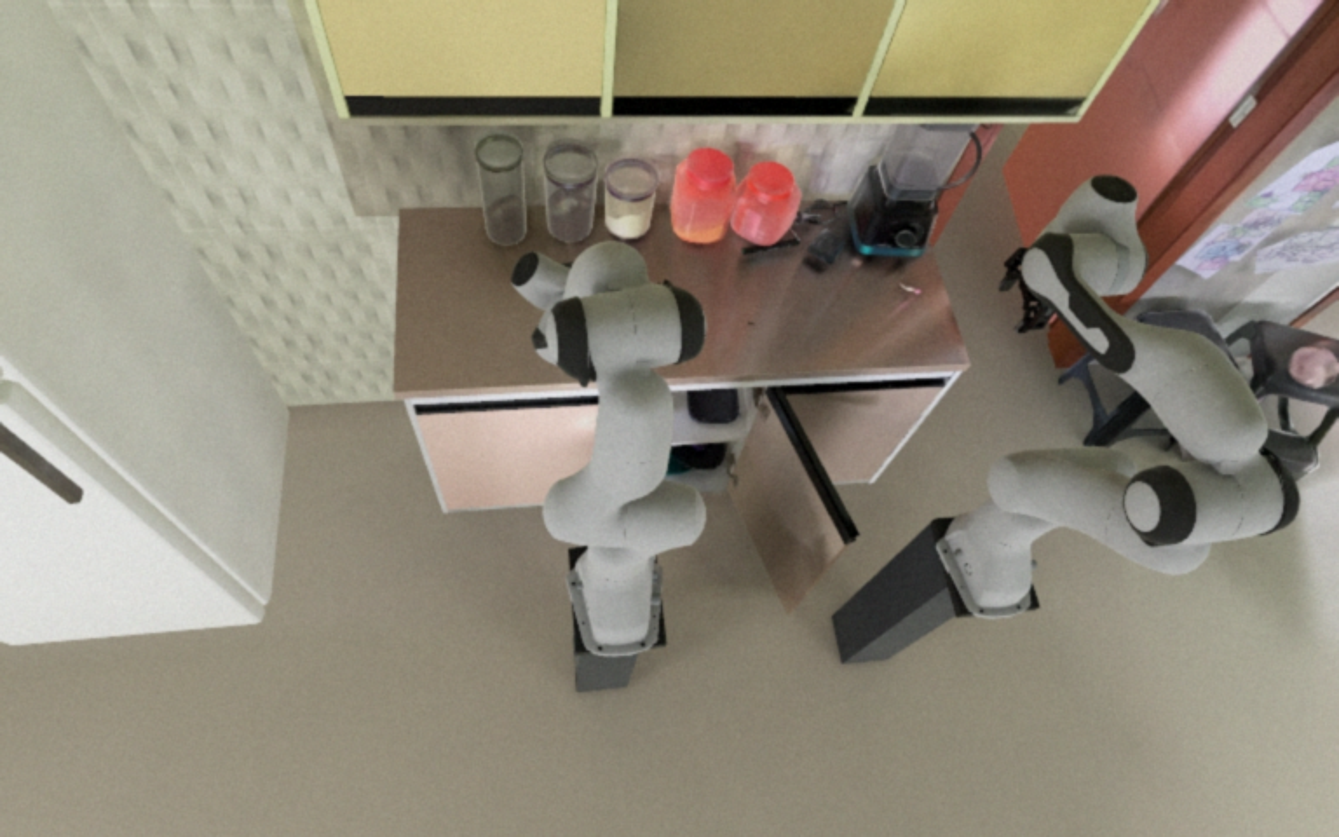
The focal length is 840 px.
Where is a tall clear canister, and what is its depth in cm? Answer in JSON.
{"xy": [506, 224], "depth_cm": 185.4}
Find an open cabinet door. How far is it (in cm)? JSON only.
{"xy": [790, 553], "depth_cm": 210.9}
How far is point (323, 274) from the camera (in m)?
2.106
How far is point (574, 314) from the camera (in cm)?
109.4
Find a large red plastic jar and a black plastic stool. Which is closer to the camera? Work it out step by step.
Large red plastic jar: at (693, 208), depth ≈ 186.5 cm
Black plastic stool: at (1102, 429), depth ≈ 278.2 cm
Depths: 186.5 < 278.2
Answer: large red plastic jar
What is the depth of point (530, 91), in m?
1.286
